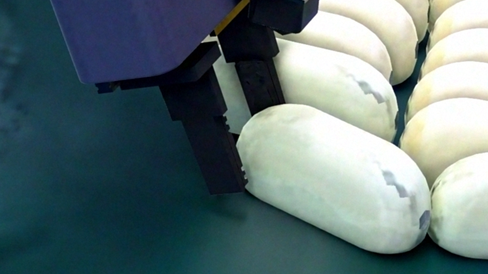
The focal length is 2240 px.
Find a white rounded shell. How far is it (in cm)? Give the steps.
Location: (328, 183)
Opposite edges: (241, 131), (429, 221)
Apparent size = √((429 - 241)² + (221 - 131)²) = 208 px
Real size ≈ 9.1 cm
Depth = focal length · real size / apparent size = 2240 · 9.1 / 208 = 98.0 cm
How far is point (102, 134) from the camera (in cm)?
101.0
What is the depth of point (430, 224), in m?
0.962
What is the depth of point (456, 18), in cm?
106.8
